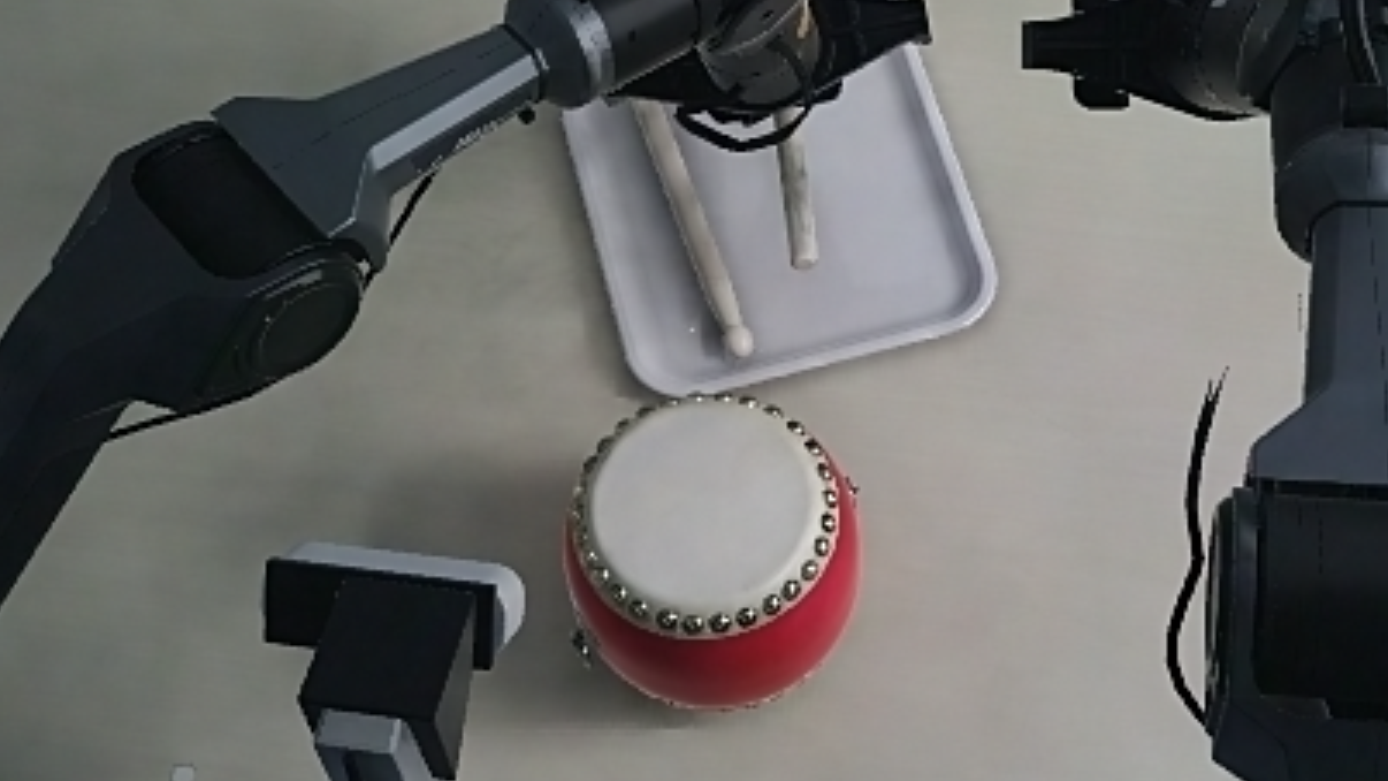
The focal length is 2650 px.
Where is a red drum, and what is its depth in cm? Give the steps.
Position in the image: (771, 540)
Edge pixels: (711, 397), (711, 711)
Size in the image = 711 - 397 = 314 px
Actual size ~ 14.5 cm
Distance = focal length * actual size / size in the image = 2650 * 14.5 / 314 = 122.4 cm
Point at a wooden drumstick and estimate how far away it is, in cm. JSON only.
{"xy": [650, 108], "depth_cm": 142.3}
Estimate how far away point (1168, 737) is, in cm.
124.5
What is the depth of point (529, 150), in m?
1.438
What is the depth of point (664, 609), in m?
1.179
